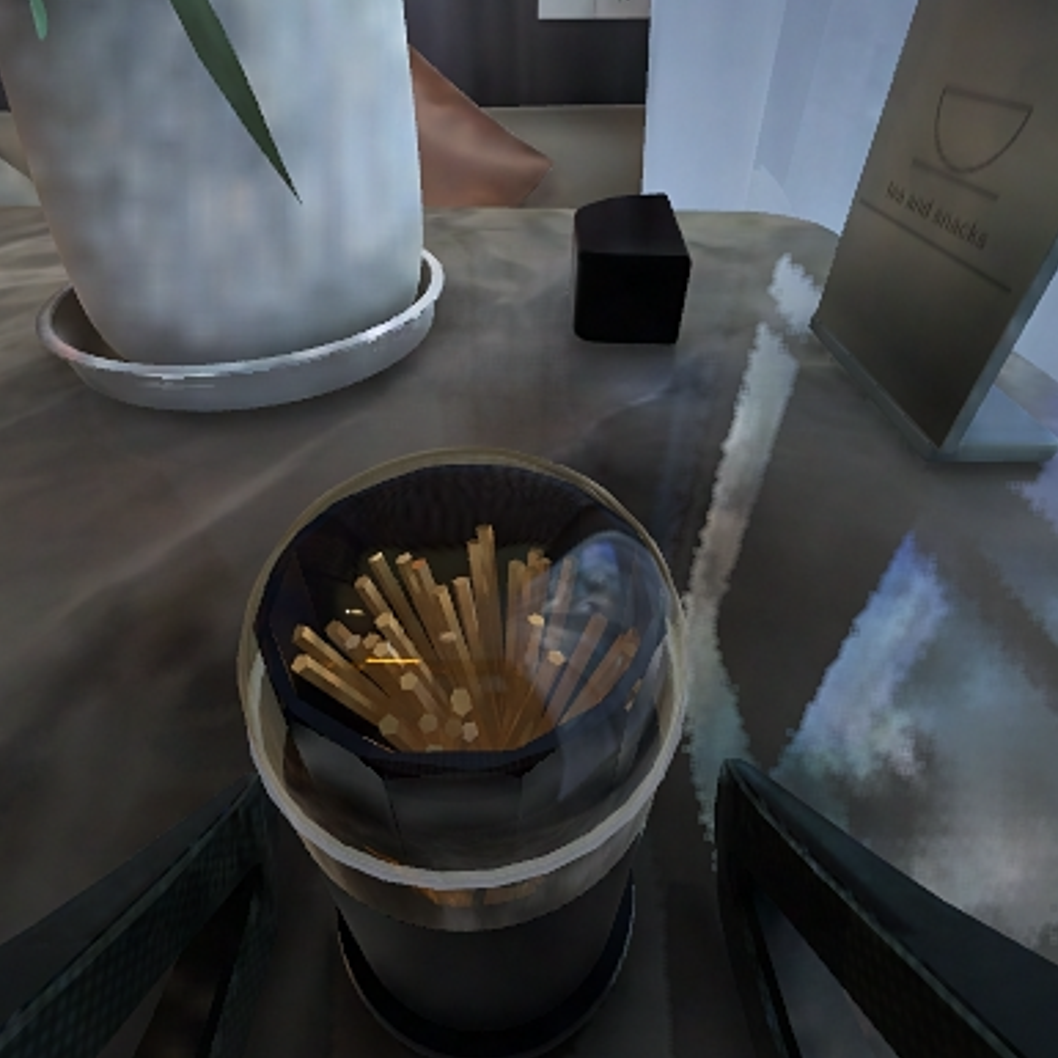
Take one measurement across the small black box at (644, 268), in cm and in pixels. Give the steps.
Real span ≈ 4.7 cm
Opposite edges: (571, 265), (689, 271)
Apparent span = √((689 − 571)² + (271 − 265)²) = 118 px
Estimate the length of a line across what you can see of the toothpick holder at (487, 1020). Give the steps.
Real span ≈ 4.1 cm
Opposite edges: (349, 970), (629, 937)
Apparent span = √((629 − 349)² + (970 − 937)²) = 282 px
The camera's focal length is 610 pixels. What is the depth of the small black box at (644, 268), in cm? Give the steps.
Distance from the camera = focal length × real span ÷ apparent span = 610 × 4.7 ÷ 118 = 24.3 cm
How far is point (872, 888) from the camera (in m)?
0.060
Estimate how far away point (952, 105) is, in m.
0.177
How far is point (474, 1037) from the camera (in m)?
0.082
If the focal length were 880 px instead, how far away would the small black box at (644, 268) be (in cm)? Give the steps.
Distance from the camera = focal length × real span ÷ apparent span = 880 × 4.7 ÷ 118 = 35.1 cm
